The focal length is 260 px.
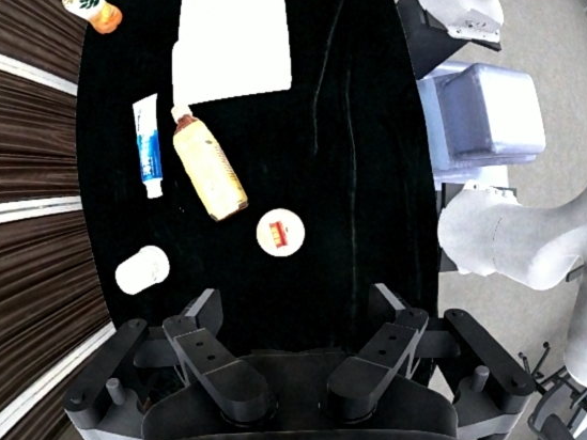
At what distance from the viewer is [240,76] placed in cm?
39.2

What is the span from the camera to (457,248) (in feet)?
1.292

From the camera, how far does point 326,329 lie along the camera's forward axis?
0.468m

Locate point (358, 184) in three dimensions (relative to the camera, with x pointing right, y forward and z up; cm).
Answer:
(11.1, 43.5, 6.1)

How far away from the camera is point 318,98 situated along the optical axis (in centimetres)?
41.7

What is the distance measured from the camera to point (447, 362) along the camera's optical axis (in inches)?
3.38

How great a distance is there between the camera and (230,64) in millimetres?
384

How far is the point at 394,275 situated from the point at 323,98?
0.340 metres

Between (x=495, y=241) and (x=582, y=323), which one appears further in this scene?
(x=495, y=241)

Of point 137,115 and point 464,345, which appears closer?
point 464,345

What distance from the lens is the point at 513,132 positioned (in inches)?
15.28

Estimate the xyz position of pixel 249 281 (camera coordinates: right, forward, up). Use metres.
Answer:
(-0.079, 0.456, -0.109)

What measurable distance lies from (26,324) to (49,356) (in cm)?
13.7

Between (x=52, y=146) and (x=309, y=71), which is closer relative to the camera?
(x=309, y=71)

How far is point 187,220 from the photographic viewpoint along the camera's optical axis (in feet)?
1.454

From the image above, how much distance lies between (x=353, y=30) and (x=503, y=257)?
0.461m

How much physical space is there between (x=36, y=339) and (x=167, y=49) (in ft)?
2.790
